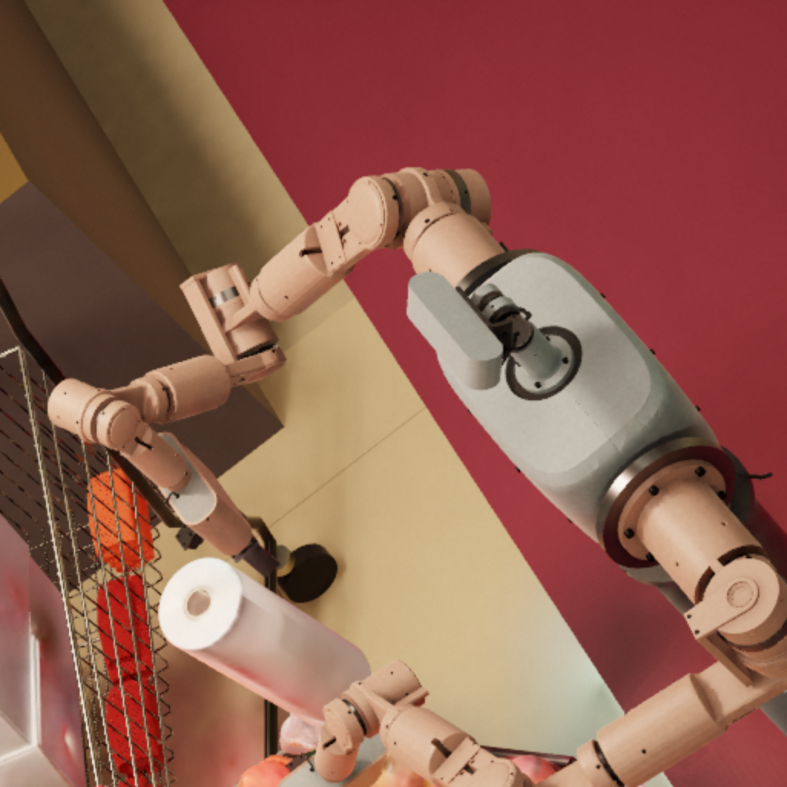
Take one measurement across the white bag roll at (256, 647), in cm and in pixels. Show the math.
Physical span ~ 11.2 cm
Opposite edges: (235, 681), (286, 601)
Span in pixels = sqrt((286 - 235)**2 + (681 - 601)**2) = 95 px
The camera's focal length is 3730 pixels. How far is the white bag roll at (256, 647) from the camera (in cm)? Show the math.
Depth = focal length * physical span / span in pixels = 3730 * 11.2 / 95 = 439.7 cm
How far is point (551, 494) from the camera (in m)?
3.988
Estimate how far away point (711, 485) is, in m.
3.991
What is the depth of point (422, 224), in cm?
427.8
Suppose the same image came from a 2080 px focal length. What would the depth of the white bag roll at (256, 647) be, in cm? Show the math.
Depth = focal length * physical span / span in pixels = 2080 * 11.2 / 95 = 245.2 cm
